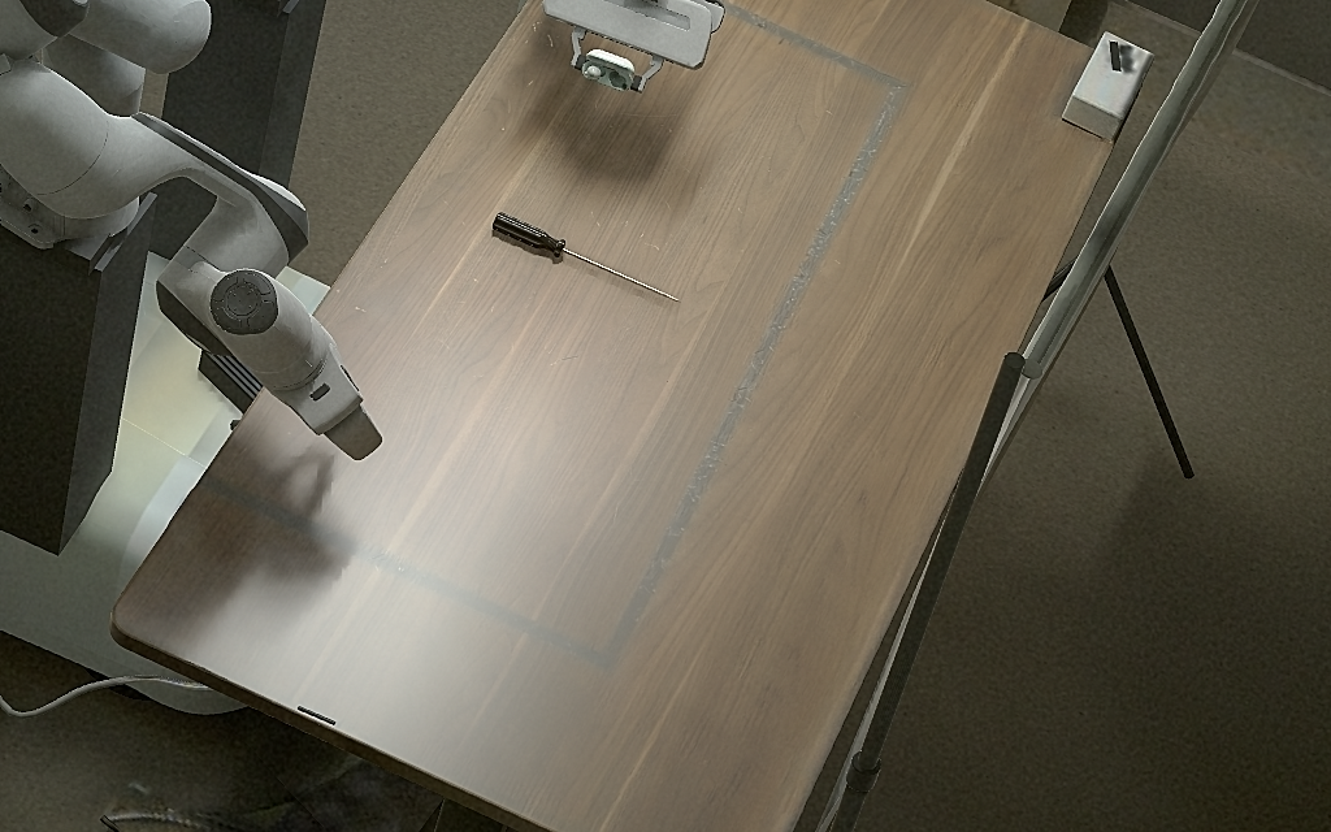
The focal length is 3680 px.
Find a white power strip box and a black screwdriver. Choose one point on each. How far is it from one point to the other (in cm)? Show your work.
White power strip box: at (1108, 70), depth ≈ 465.5 cm
Black screwdriver: at (516, 226), depth ≈ 429.0 cm
Gap across the image ≈ 76.5 cm
Depth gap = 465.5 − 429.0 = 36.5 cm
Straight-line distance = √(gap across the image² + depth gap²) = √(76.5² + 36.5²) = 84.8 cm
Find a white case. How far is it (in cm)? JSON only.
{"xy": [616, 79], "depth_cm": 431.2}
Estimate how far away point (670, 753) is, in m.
3.871
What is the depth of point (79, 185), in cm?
362.3
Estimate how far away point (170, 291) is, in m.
3.801
